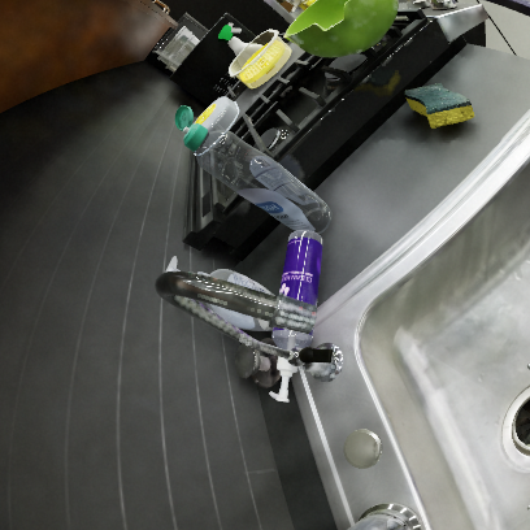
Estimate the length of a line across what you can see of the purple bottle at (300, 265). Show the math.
Physical span ~ 4.5 cm
Edges: (284, 263), (320, 269)
Span in the image = sqrt((320 - 284)**2 + (269 - 263)**2) = 36 px
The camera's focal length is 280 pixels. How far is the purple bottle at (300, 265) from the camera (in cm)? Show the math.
Depth = focal length * physical span / span in the image = 280 * 4.5 / 36 = 35.0 cm
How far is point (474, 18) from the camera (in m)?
0.276
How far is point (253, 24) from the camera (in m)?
1.297
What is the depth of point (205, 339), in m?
0.349
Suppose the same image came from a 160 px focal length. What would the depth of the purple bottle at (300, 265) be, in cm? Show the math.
Depth = focal length * physical span / span in the image = 160 * 4.5 / 36 = 20.0 cm
